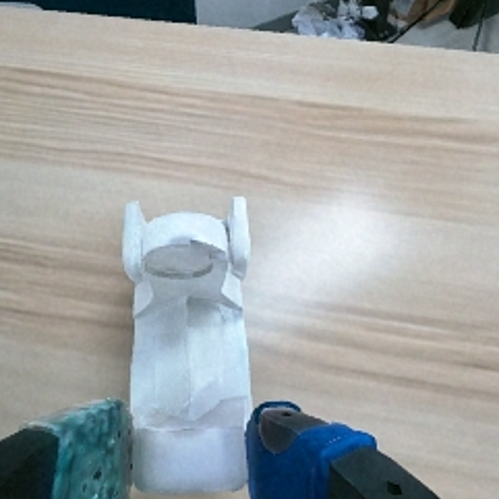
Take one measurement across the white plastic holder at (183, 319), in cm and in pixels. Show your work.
Actual span ≈ 3.7 cm
Edge pixels: (132, 348), (246, 344)
Span in pixels = √((246 - 132)² + (348 - 344)²) = 114 px
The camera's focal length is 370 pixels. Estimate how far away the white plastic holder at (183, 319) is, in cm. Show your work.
Distance from the camera = focal length × actual span / span in pixels = 370 × 3.7 / 114 = 12.0 cm
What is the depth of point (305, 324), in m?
0.16
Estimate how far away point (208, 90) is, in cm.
24.7
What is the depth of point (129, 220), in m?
0.13
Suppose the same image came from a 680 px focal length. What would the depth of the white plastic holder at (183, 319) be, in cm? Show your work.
Distance from the camera = focal length × actual span / span in pixels = 680 × 3.7 / 114 = 22.1 cm
